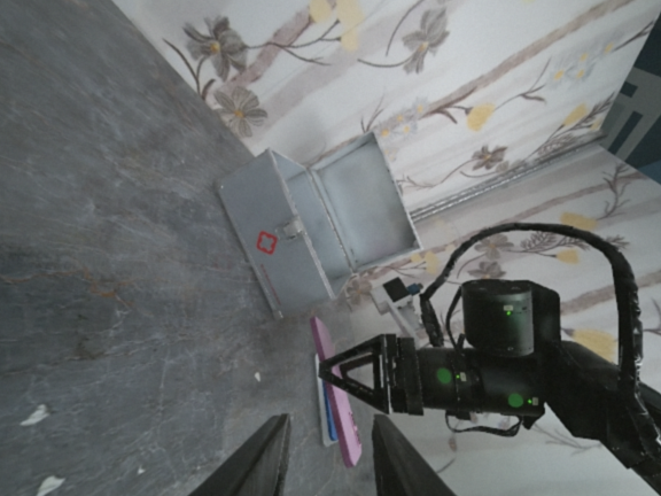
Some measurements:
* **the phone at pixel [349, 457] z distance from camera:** 18.7cm
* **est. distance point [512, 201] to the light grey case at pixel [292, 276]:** 81.7cm
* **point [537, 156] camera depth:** 73.8cm
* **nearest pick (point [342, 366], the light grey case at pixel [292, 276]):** point [342, 366]
